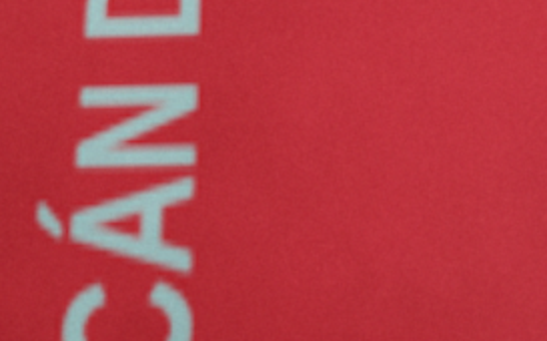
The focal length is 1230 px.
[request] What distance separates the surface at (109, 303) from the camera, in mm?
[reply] about 106 mm
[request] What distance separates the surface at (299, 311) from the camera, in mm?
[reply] about 104 mm
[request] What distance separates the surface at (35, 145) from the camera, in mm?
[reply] about 112 mm
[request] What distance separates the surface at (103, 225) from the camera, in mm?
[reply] about 109 mm
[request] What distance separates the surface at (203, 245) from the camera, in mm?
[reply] about 107 mm
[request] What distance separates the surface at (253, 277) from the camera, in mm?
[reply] about 106 mm
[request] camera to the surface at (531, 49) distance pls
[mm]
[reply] about 113 mm
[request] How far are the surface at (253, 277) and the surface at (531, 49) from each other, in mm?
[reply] about 33 mm
